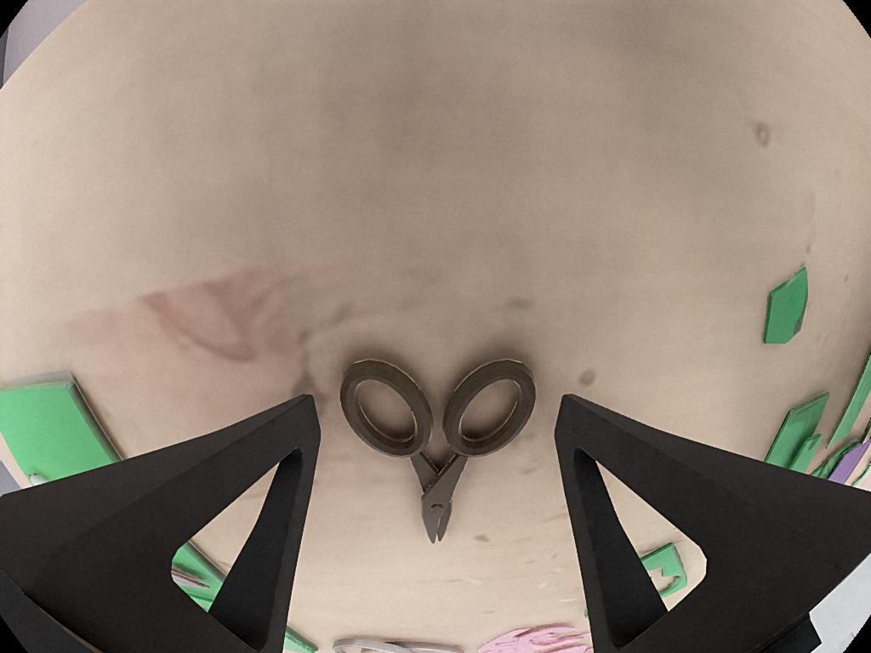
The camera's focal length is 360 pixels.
Counting only the direction the gripper points, the point at column 519, row 638 is ahead of the jaw tips by 1cm.
Counting only the direction the gripper points, the point at column 435, row 569 is ahead of the jaw tips by 1cm.
Seen from the camera, the small green offcut at column 790, row 312 lies at a depth of 9cm.
The thin grey-white ring at column 338, row 644 is located 26cm from the end effector's fingertips.
Distance from the claw tips to the point at column 526, row 331 is estimated at 3cm.
Aligning the TCP with the small green offcut at column 790, row 312 requires a shift to the right.
